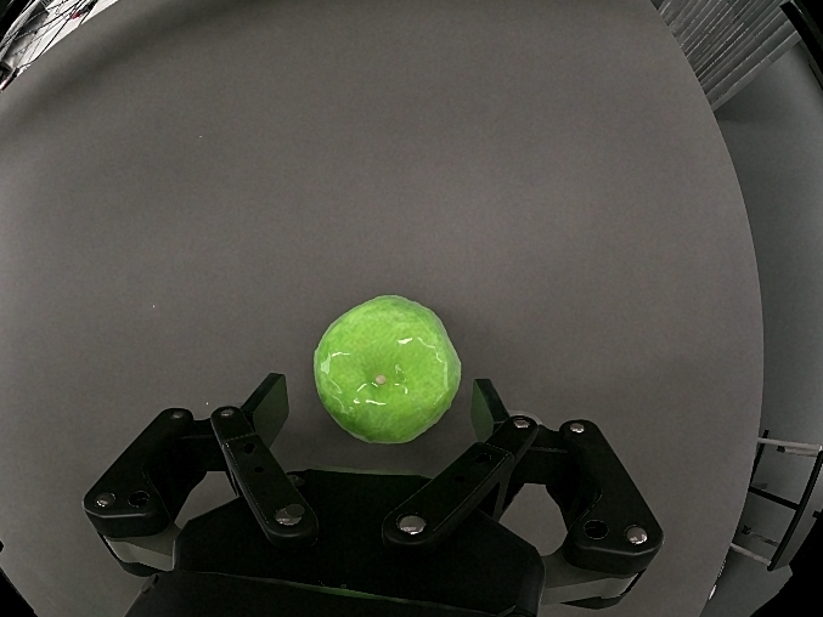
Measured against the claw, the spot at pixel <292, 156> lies left.
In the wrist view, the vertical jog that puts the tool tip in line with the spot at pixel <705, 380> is 3.7 centimeters down.
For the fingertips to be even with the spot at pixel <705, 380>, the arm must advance 3.6 centimeters.
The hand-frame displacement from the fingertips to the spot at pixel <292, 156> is 7.0 centimeters to the left, 13.0 centimeters up and 8.6 centimeters forward.
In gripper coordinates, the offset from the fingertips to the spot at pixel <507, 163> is 8.3 centimeters to the right, 12.4 centimeters up and 8.4 centimeters forward.
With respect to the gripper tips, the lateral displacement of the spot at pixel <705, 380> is 26.7 centimeters to the right.
